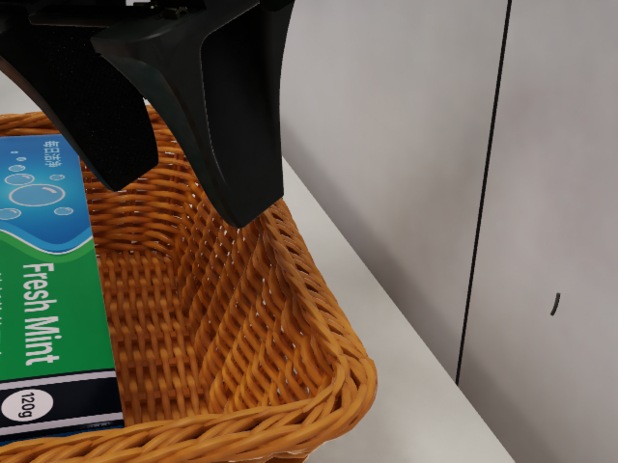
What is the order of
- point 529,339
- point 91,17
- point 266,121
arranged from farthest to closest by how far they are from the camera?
point 529,339 > point 266,121 > point 91,17

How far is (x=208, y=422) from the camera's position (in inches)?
9.67

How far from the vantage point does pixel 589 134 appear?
0.311 meters

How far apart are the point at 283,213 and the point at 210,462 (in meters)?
0.145

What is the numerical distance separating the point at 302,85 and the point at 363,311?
0.236 meters

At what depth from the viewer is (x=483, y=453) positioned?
37.2cm

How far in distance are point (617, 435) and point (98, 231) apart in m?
0.296

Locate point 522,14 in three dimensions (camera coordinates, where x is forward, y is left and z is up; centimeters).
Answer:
(34.4, -8.5, 8.7)

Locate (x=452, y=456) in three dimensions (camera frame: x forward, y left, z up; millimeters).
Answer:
(370, -61, -97)

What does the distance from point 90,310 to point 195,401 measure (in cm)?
8.0

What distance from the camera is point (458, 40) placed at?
400 mm

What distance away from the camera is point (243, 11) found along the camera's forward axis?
0.718ft

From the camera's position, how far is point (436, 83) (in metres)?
0.426

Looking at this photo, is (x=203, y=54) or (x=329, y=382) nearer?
(x=203, y=54)

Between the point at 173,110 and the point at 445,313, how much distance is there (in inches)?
9.98

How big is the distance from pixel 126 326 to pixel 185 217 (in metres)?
0.081

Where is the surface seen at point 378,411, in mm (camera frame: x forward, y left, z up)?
(395, -32, -83)

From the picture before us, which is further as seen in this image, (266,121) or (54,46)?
(54,46)

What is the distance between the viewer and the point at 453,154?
16.41 inches

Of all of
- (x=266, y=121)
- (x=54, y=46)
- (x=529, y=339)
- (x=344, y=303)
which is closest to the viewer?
(x=266, y=121)

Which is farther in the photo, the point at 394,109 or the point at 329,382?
the point at 394,109

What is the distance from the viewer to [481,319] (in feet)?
1.333

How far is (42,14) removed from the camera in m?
0.249
